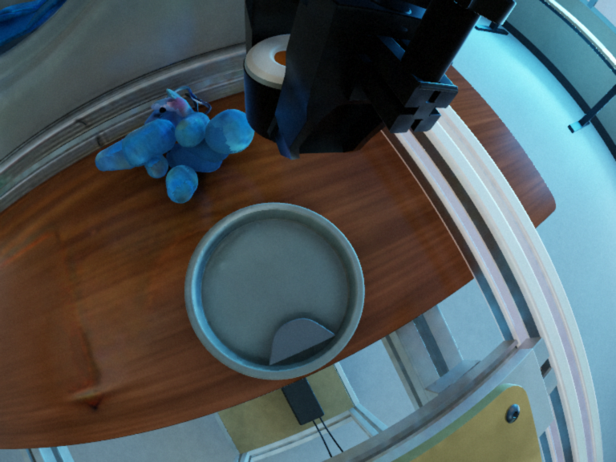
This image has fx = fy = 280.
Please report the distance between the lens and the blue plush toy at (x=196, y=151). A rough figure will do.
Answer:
About 15cm.
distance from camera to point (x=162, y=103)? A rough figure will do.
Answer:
About 13cm.
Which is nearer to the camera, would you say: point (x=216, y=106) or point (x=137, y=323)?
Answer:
Point (x=137, y=323).
